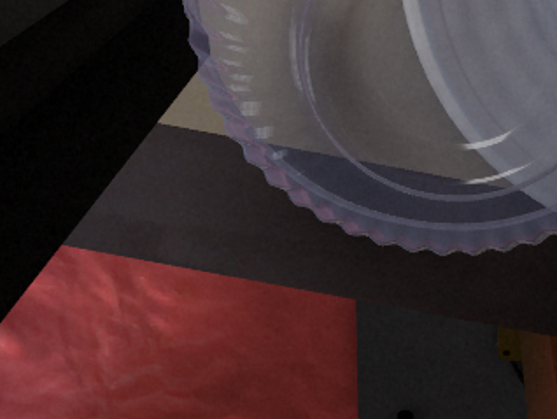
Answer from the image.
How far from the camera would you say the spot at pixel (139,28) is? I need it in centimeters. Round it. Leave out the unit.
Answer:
11
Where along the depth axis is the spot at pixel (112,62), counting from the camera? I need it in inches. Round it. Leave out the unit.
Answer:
4
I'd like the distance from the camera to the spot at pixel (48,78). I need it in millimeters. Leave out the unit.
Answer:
85
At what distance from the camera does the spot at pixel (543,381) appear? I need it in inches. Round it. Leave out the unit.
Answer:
22
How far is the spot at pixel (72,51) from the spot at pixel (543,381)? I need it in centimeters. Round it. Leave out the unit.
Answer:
52
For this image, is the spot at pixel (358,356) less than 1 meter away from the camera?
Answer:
Yes.
